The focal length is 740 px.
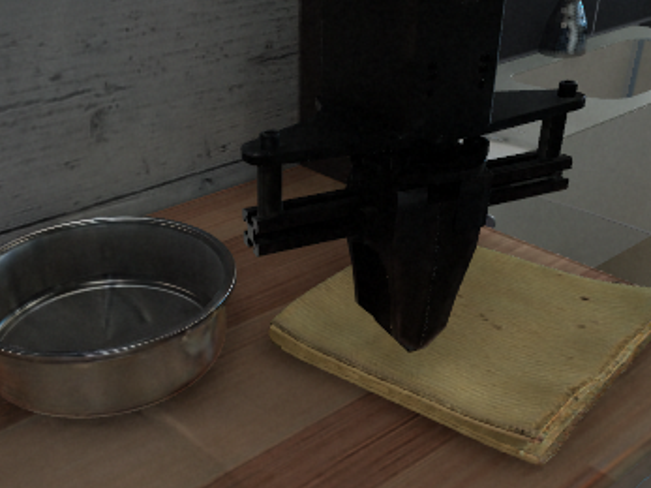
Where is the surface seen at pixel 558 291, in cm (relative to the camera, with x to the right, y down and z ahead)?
(8.5, 1.8, 29.1)

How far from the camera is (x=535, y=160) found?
0.224 meters

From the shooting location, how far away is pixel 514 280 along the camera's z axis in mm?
298

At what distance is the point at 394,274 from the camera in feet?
0.664

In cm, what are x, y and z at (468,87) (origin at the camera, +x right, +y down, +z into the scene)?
(3.4, -3.8, 18.9)

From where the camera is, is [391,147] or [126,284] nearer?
[391,147]

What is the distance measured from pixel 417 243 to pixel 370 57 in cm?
4.9

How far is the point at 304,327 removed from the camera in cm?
26.0

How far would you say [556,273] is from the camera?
0.302 metres

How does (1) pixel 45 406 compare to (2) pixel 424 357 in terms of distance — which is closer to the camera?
(1) pixel 45 406

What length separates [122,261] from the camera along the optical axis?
0.971ft

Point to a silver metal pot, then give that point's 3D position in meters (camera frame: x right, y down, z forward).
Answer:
(29, 316), at (-0.115, 0.028, 0.275)

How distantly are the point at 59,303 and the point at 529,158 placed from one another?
18.0 centimetres

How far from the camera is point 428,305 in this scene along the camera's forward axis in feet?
0.707

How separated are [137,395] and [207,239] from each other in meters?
0.071

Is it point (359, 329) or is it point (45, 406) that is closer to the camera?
point (45, 406)

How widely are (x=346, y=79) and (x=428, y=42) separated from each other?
3.3 centimetres

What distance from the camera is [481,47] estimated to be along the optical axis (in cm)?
18.6
